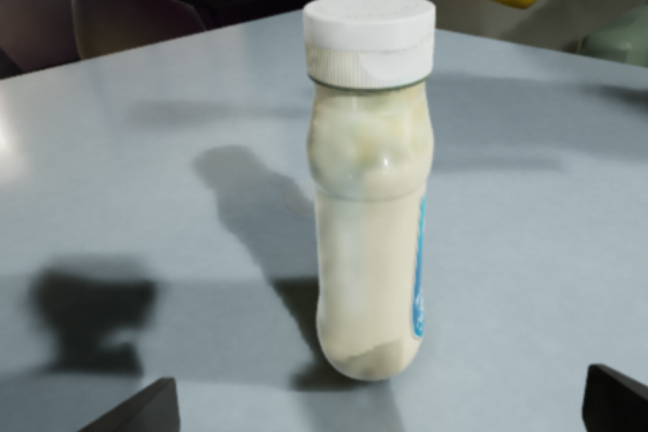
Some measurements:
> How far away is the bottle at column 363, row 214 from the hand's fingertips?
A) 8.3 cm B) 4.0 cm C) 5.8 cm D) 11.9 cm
C
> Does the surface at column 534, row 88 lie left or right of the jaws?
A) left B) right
B
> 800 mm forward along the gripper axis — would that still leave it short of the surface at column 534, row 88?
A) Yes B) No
B
